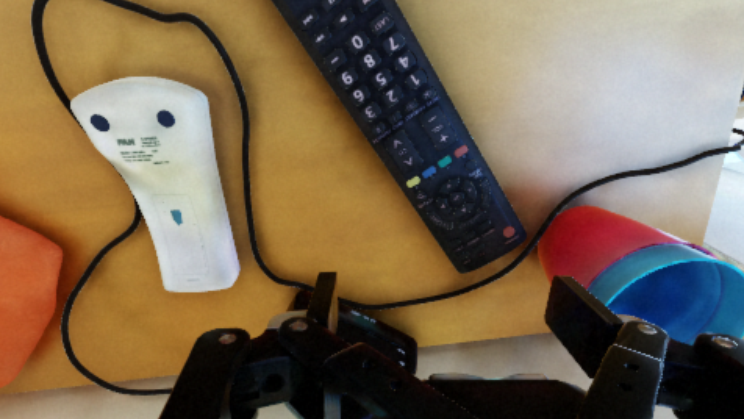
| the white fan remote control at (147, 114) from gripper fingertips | 16.8 cm |
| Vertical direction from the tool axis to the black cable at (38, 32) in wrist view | up |
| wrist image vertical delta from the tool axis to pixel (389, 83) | 8.1 cm up |
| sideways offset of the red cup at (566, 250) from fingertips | 8.6 cm to the right |
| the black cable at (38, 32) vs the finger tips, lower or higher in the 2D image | higher |
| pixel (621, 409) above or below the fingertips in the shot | below |
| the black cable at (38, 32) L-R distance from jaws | 18.6 cm to the left |
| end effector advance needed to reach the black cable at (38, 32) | 6.4 cm |
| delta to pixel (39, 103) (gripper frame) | 22.5 cm to the left, 7.1 cm up and 10.3 cm forward |
